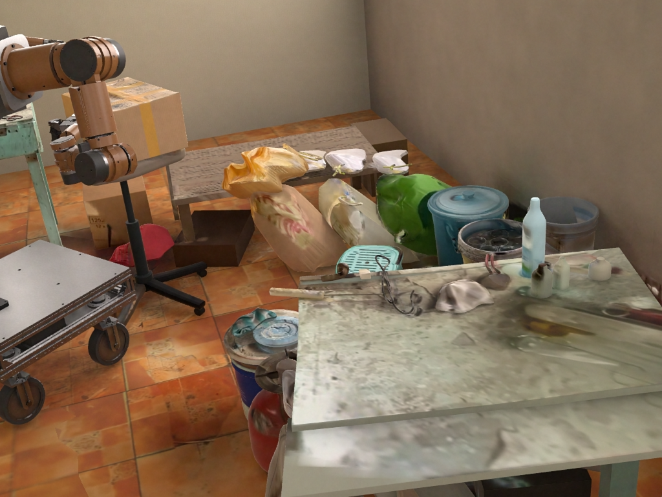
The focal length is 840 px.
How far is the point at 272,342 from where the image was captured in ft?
8.830

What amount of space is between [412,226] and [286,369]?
1.317m

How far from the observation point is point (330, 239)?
3741 millimetres

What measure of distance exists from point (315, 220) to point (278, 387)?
1339 millimetres

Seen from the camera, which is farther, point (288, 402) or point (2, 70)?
point (2, 70)

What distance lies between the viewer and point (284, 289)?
2.397 metres

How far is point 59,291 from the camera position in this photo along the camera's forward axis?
9.761 feet

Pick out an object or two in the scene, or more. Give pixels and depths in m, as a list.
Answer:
- yellow sack [262,173]: 3.560 m
- light blue bottle [535,219]: 2.278 m
- black swivel chair [141,272]: 3.586 m

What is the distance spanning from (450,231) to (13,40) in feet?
5.914

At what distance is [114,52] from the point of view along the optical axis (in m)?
2.479

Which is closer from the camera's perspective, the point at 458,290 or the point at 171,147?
the point at 458,290

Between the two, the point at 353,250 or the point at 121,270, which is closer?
the point at 121,270

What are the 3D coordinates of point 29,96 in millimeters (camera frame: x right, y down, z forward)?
(-927, -466, 2579)

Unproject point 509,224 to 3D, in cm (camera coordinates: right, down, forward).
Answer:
(71.6, -9.4, 335.9)

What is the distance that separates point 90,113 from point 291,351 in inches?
36.78

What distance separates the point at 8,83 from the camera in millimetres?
2492

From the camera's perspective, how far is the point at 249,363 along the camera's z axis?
266.7 centimetres

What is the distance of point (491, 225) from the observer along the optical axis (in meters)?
3.386
